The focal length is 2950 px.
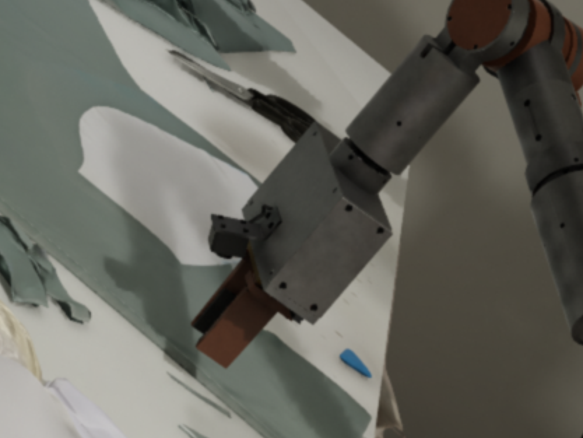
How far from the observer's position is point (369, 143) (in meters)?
1.964

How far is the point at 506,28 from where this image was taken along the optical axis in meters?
1.937

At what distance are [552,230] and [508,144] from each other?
2.685m

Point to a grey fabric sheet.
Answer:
(10, 69)

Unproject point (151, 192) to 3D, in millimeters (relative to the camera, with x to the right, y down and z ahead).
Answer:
(-111, -21, 2349)

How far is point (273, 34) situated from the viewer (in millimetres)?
3174

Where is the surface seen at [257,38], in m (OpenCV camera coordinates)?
(-0.035, -0.190, 3.103)

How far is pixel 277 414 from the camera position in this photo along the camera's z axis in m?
2.113

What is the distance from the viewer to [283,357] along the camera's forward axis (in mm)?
2238

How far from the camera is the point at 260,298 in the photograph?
77.60 inches

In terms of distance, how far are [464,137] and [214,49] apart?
168.1 centimetres

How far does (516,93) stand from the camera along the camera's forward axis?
194.8cm

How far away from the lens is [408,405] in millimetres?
4674
